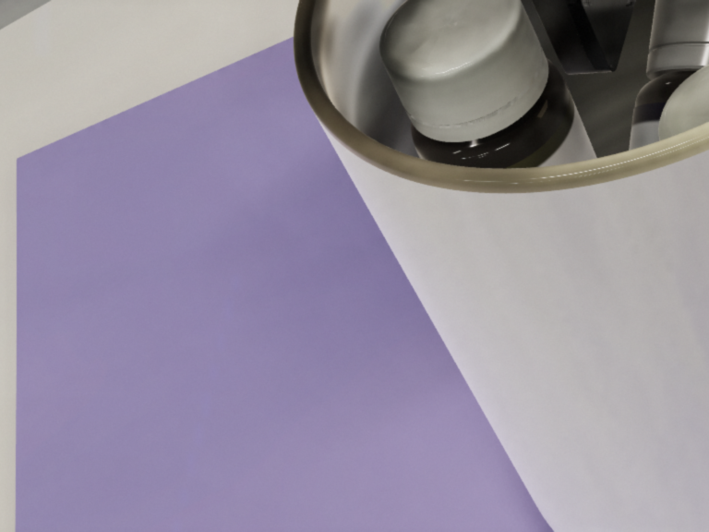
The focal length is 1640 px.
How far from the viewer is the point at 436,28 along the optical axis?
231mm

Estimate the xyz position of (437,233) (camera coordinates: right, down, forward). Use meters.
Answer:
(0.010, -0.004, 0.200)

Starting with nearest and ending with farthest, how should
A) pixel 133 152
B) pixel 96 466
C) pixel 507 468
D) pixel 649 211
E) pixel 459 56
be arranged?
pixel 649 211 < pixel 459 56 < pixel 507 468 < pixel 96 466 < pixel 133 152

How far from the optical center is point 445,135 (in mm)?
233

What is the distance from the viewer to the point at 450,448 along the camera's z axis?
293 millimetres

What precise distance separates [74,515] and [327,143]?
3.94 inches

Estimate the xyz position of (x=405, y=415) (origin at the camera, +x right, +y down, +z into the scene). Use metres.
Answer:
(0.009, 0.027, 0.302)

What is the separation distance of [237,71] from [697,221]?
0.221 m

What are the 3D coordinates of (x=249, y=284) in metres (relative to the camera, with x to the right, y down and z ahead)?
(-0.022, 0.004, 0.342)

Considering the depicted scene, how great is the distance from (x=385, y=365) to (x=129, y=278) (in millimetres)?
74

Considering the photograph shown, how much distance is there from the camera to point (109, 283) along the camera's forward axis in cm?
36.0

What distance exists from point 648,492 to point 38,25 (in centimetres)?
27.3

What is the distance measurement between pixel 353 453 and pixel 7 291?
0.372 feet

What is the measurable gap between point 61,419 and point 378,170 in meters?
0.159

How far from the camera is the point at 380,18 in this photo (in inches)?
9.43

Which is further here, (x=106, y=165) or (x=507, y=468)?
(x=106, y=165)

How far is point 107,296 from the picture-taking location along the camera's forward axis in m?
0.357

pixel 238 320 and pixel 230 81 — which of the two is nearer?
pixel 238 320

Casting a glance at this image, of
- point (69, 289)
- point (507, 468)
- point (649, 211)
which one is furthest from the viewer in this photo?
point (69, 289)

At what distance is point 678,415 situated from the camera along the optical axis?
211 mm

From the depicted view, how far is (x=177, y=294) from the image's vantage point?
0.348m

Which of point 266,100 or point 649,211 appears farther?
point 266,100

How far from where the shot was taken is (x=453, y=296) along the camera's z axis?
21.2 cm
